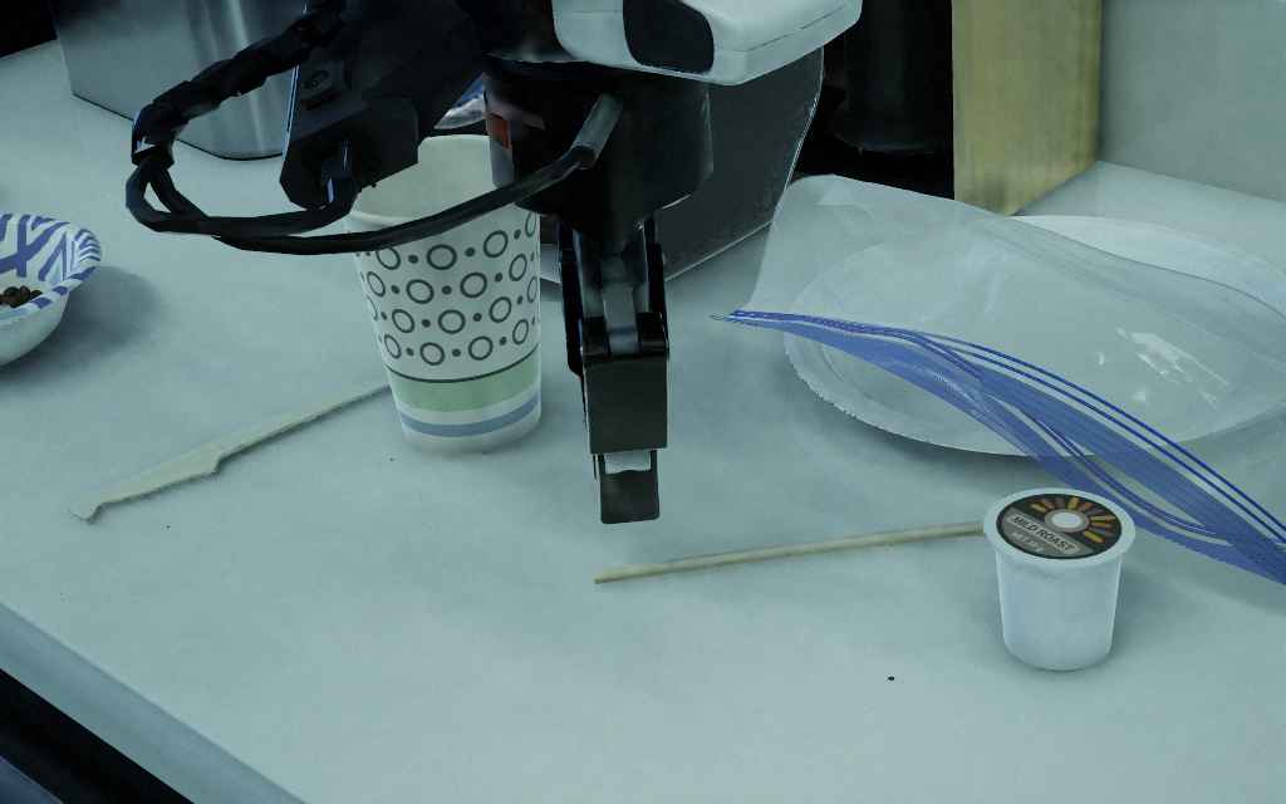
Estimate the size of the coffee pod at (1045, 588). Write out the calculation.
Actual span ≈ 6.2 cm
Edges: (1028, 663), (1068, 488)
Apparent span = √((1068 - 1028)² + (663 - 488)²) = 180 px
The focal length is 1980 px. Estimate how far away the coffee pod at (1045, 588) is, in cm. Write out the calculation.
Distance from the camera = focal length × actual span / apparent span = 1980 × 6.2 / 180 = 68.2 cm
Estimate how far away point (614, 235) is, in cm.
63.9
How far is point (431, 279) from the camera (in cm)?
78.9
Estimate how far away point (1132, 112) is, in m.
1.03
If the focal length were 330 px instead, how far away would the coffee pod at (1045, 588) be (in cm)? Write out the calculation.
Distance from the camera = focal length × actual span / apparent span = 330 × 6.2 / 180 = 11.4 cm
